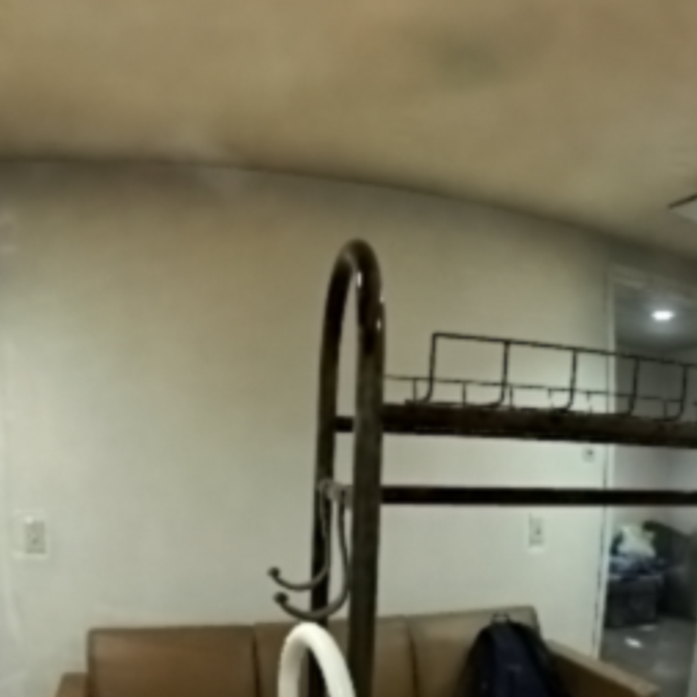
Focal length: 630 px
- point column 34, row 78 to the clothes rack near column 365, row 516 dist (meters): 1.81
- nearest to cam (point column 519, row 84|the clothes rack near column 365, row 516): clothes rack near column 365, row 516
- camera range to point column 163, row 75 (meters): 1.71
- point column 376, row 400 observed depth (meters): 0.41
- est. distance point column 376, row 400 to point column 519, row 84 (meters): 1.64
- point column 365, row 59 camera depth (meters): 1.66
- range point column 489, row 12 to point column 365, row 59 (meters): 0.39
